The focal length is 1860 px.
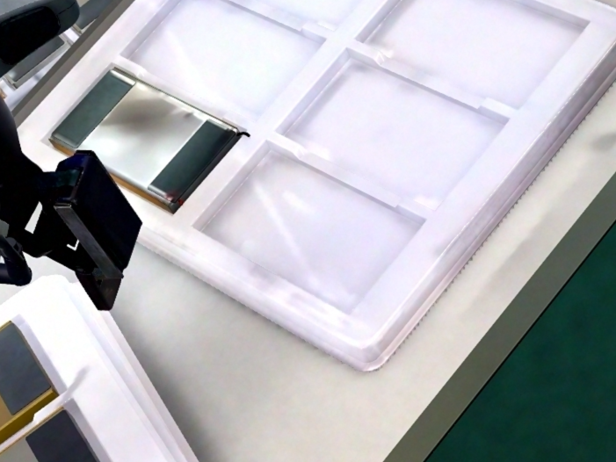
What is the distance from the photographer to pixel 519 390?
37.18 inches

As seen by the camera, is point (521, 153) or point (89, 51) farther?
point (89, 51)

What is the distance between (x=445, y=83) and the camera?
42.30 inches

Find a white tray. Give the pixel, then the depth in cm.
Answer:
(419, 44), 110.4 cm

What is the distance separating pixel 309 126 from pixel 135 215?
8.97 inches

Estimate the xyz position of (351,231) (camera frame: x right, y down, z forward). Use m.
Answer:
(0.024, 0.000, 1.040)

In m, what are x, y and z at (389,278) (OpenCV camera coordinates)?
(0.044, 0.026, 1.000)

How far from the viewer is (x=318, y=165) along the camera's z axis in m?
1.074

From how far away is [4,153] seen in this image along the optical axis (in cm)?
84.6

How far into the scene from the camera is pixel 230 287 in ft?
3.452

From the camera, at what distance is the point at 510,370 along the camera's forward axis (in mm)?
953

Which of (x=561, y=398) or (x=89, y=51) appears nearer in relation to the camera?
(x=561, y=398)

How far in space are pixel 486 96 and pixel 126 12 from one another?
27.1 cm

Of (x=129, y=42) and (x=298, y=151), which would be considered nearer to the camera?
(x=298, y=151)

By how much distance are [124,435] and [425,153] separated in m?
0.237

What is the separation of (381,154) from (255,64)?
0.410 feet

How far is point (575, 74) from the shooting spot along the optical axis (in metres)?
1.035

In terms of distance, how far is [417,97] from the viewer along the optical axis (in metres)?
1.080
